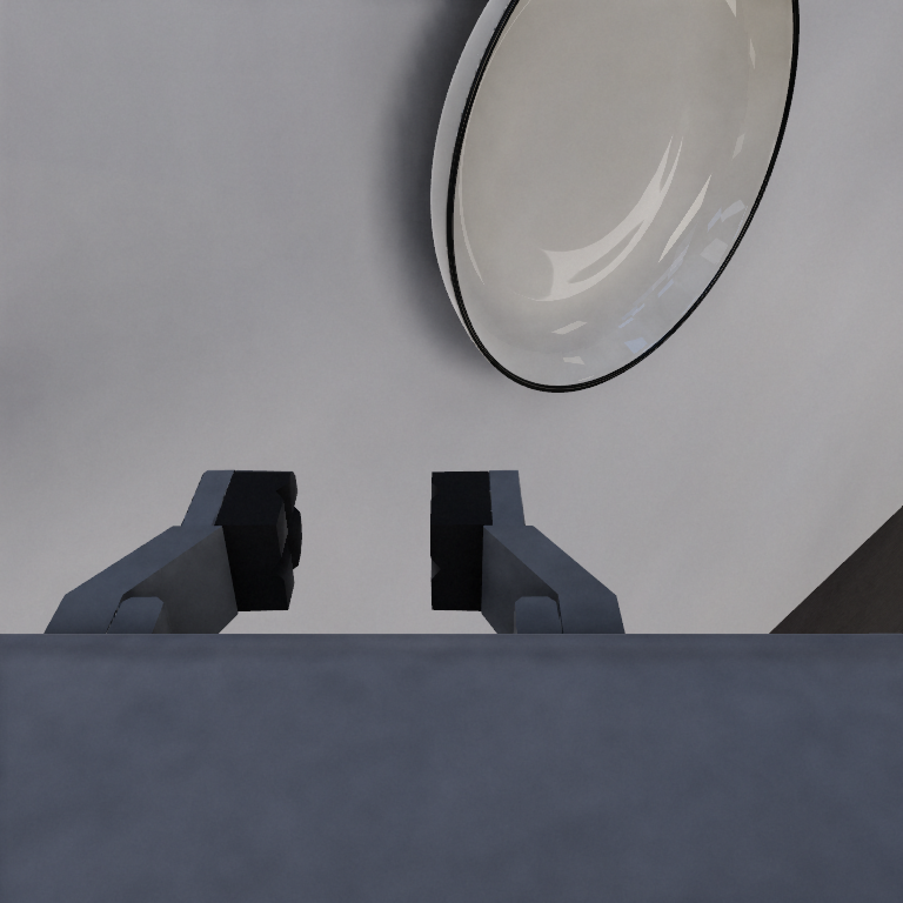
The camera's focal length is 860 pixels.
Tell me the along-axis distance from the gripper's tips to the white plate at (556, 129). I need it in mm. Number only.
201
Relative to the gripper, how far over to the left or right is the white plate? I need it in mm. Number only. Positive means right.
+53
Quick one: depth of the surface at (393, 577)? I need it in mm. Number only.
392
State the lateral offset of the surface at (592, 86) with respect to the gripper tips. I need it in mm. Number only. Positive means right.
+65
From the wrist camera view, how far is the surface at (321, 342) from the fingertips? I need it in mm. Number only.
159
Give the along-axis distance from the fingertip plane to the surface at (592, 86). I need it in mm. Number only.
210
